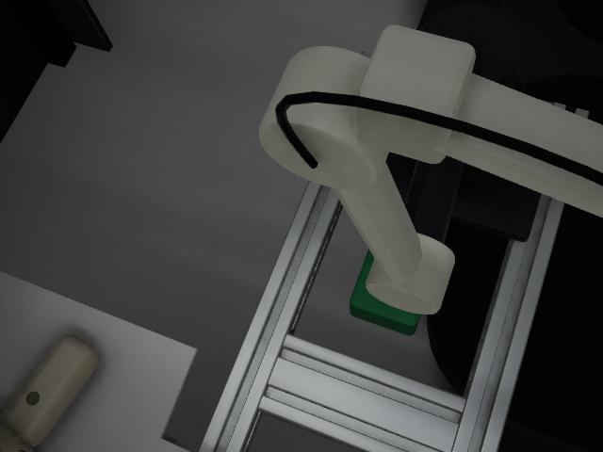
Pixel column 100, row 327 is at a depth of 0.49 metres.
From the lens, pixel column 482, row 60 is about 0.41 metres away.
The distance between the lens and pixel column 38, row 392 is 0.45 metres.
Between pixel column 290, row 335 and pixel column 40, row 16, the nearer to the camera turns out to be pixel column 290, row 335.
